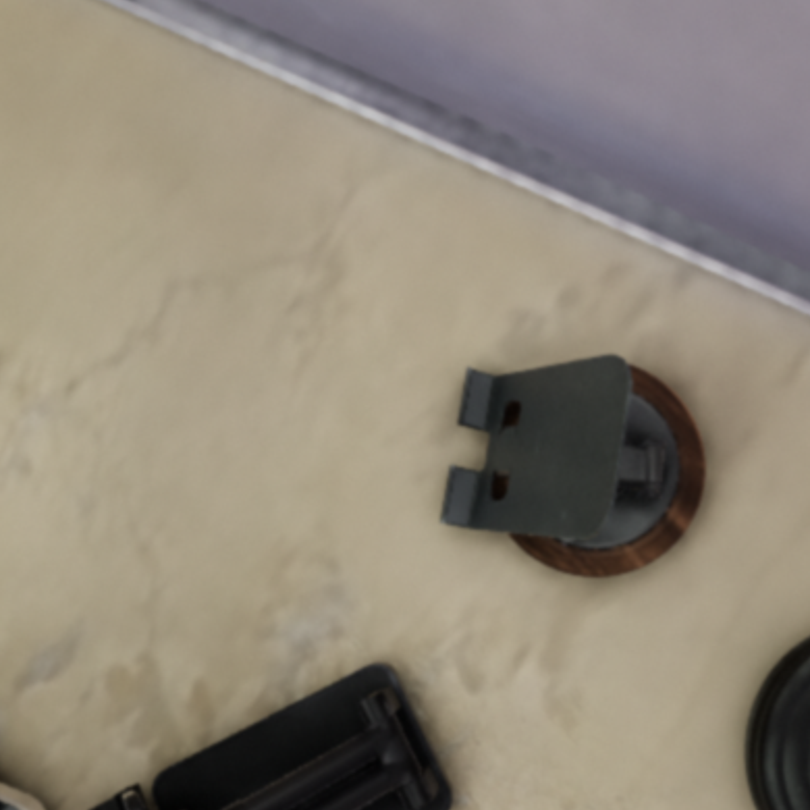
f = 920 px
Q1. Teleop here, how wide is the dark grey phone stand at [599, 455] so I can set the jaws? Round it.
A1. approximately 9 centimeters

